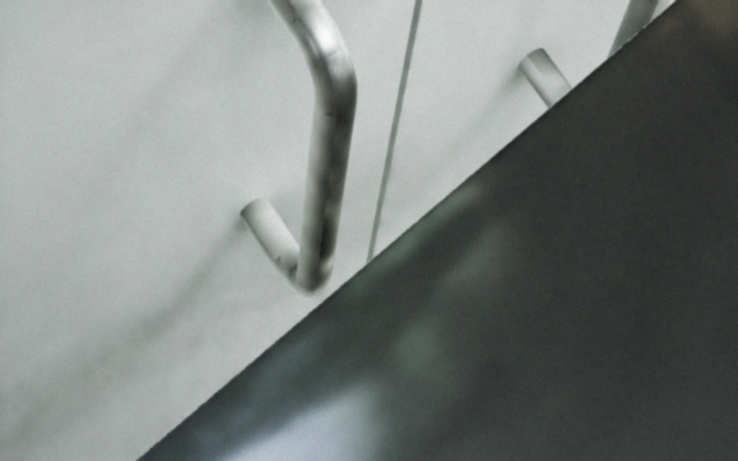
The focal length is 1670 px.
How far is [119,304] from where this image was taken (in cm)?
39.6

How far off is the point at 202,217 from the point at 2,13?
0.390ft

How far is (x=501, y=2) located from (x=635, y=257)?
0.572 feet

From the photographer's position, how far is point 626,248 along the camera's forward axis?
0.211 metres

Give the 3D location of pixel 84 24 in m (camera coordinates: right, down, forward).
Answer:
(-0.049, -0.035, 0.286)

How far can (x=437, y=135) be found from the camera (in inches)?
16.59

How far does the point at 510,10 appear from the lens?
383 mm

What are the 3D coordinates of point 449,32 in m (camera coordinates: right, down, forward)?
(0.018, -0.044, 0.373)

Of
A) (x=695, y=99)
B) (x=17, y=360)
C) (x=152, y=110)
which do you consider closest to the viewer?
(x=695, y=99)

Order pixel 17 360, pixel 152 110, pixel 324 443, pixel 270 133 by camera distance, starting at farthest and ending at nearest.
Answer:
pixel 17 360 > pixel 270 133 > pixel 152 110 > pixel 324 443

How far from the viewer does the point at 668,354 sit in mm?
205

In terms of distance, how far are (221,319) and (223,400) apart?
0.814ft

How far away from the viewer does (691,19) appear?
8.92 inches

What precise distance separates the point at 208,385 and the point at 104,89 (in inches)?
7.46

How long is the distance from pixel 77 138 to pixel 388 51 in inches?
3.09

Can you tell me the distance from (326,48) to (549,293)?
98 mm

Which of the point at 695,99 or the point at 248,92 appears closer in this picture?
the point at 695,99

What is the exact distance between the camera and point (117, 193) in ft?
1.136

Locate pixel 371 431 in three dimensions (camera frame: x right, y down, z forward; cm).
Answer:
(0.0, 2.4, 19.8)

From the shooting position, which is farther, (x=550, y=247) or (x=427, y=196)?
(x=427, y=196)

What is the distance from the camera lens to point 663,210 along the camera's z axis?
0.701 ft

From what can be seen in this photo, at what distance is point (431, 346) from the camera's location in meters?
0.203
